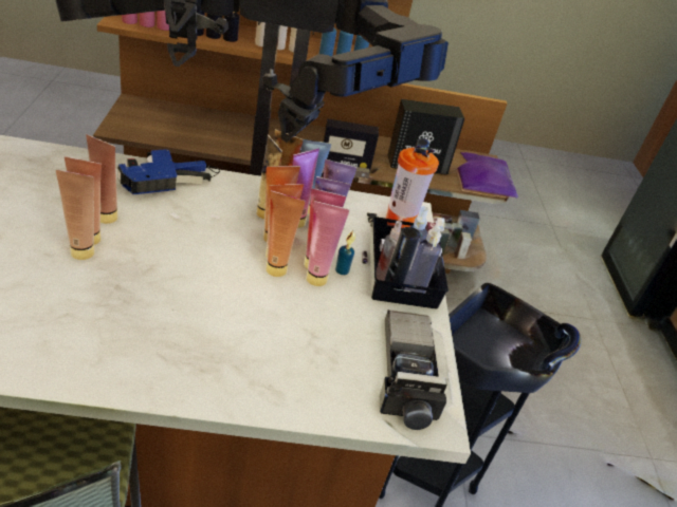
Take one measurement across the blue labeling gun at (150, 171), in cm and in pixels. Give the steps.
Actual size ≈ 23.0 cm
Edges: (117, 175), (208, 165)
Size in pixels = √((208 − 117)² + (175 − 165)²) = 92 px
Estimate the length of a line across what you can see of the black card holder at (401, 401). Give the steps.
Actual size ≈ 11.4 cm
Edges: (379, 396), (440, 415)
Size in pixels = √((440 − 379)² + (415 − 396)²) = 64 px
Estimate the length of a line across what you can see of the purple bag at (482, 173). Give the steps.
Actual size ≈ 24.8 cm
Edges: (456, 169), (511, 179)
Size in pixels = √((511 − 456)² + (179 − 169)²) = 56 px
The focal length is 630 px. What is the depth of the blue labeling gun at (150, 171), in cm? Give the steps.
Depth = focal length × actual size ÷ size in pixels = 630 × 23.0 ÷ 92 = 157.5 cm
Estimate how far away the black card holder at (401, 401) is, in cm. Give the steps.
Depth = focal length × actual size ÷ size in pixels = 630 × 11.4 ÷ 64 = 112.2 cm
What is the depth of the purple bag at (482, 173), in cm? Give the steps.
Depth = focal length × actual size ÷ size in pixels = 630 × 24.8 ÷ 56 = 279.0 cm
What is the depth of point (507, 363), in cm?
170.7
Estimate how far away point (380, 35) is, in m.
1.395
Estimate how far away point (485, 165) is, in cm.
283.8
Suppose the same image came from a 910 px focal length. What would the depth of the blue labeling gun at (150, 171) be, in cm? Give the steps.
Depth = focal length × actual size ÷ size in pixels = 910 × 23.0 ÷ 92 = 227.5 cm
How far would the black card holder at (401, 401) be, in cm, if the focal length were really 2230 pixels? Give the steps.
Depth = focal length × actual size ÷ size in pixels = 2230 × 11.4 ÷ 64 = 397.2 cm
